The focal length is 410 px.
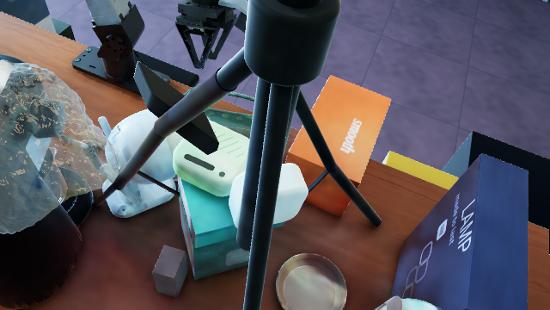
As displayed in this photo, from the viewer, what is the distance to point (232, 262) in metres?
0.637

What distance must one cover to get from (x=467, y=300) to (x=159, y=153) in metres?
0.421

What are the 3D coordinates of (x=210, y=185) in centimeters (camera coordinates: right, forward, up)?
(-8.0, 51.8, -3.8)

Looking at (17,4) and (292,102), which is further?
(17,4)

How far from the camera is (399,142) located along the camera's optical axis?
2.234 metres

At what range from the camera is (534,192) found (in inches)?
50.17

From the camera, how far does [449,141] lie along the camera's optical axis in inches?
90.13

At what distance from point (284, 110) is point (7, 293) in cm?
49.3

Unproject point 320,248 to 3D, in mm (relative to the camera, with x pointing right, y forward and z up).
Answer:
(77, 704, -158)

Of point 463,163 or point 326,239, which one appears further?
point 463,163

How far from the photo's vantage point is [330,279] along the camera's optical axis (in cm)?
67.0

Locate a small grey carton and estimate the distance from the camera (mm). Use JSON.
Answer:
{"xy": [174, 275], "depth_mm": 563}

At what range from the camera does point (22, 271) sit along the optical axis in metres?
0.525

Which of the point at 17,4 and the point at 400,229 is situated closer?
the point at 400,229

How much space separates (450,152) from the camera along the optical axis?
88.20 inches

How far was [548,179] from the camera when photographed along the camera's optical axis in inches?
51.75

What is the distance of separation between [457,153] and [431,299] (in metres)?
1.092

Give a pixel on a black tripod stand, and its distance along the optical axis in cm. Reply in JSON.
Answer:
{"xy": [282, 59], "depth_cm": 24.2}

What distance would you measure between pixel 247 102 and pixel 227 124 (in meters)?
1.555
